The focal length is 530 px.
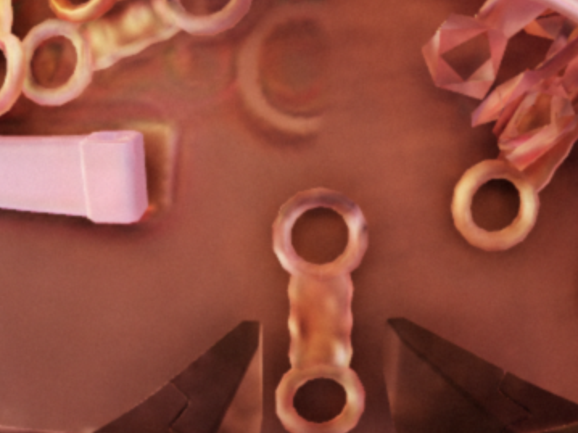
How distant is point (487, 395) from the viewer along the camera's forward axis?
0.067 metres

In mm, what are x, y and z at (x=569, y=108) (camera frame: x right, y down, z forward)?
(57, -22, 97)

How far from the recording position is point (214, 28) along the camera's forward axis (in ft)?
0.350

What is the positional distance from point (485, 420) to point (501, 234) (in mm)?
61

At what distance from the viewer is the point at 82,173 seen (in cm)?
10.1

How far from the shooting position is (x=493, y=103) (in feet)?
0.325

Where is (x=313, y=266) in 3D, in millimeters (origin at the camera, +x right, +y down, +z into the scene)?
(5, 11, 114)

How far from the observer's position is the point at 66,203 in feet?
0.348

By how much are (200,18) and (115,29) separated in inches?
0.77

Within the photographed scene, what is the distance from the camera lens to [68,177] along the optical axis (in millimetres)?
103

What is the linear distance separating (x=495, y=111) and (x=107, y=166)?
3.03 inches

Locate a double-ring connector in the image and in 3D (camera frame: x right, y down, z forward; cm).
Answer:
[308,354], at (0.4, 3.1, 11.5)

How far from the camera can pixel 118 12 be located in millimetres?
107

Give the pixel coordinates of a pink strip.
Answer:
[81,168]

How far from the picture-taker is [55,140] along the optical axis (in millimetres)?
101
